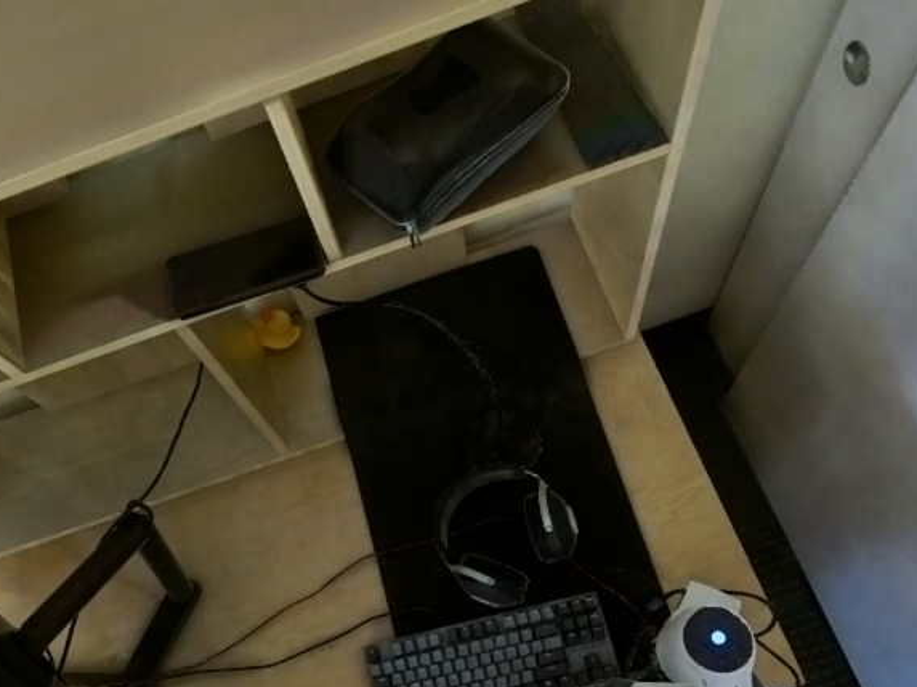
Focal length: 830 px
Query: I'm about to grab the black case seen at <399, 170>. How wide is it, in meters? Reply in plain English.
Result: Probably around 0.140 metres.
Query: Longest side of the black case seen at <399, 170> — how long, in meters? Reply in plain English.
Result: It's 0.232 metres long.
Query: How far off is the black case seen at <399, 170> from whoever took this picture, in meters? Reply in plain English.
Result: Close to 0.830 metres.
